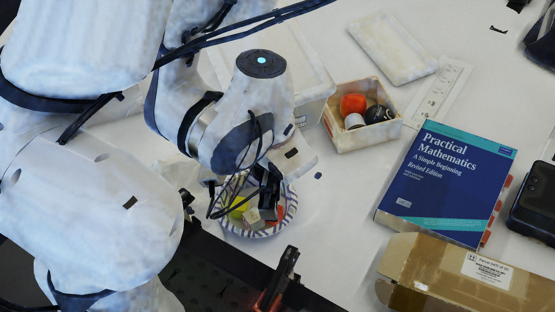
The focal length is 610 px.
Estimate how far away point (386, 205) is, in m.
1.077
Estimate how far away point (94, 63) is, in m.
0.449
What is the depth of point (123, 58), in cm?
45.9
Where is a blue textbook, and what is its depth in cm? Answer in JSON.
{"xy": [444, 169], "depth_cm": 112.0}
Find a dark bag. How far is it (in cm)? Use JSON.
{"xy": [546, 58], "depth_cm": 131.8}
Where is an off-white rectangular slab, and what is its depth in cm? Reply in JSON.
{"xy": [397, 67], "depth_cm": 132.8}
